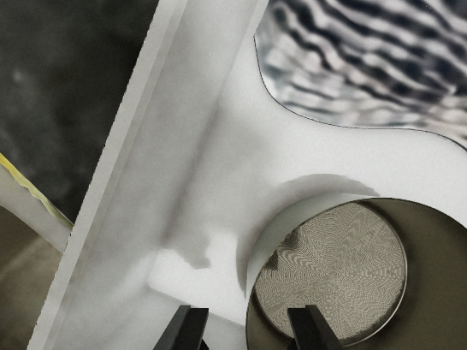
The distance from the fingertips to the point at (5, 226) is 13.7in.
Compared with the jaws, the point at (280, 72) is off to the right.
Only counting the approach direction, the point at (242, 15) is forward of the fingertip plane by 1.4in.
Seen from the wrist camera, the point at (242, 15) sits off the gripper axis vertically, at 6.2in up.
The up/down move of the end effector in its own frame that lines it up with the point at (280, 72) is 5.0in up.
Counting only the direction the gripper points, the point at (280, 72) is ahead of the jaw tips by 1.5in.
